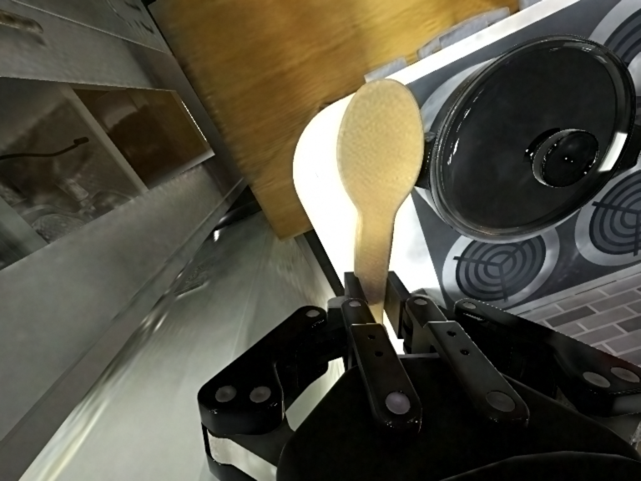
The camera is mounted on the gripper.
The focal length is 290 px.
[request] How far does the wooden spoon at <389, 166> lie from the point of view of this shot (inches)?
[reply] Roughly 5.2 in from the viewpoint.
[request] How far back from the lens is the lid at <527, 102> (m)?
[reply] The depth is 0.152 m.
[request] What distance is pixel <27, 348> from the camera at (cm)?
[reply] Approximately 26.9 cm.
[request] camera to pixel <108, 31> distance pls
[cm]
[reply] Approximately 61.8 cm.
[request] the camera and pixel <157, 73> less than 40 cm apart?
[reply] no
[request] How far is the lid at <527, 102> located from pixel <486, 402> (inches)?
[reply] Best guess: 6.2 in.
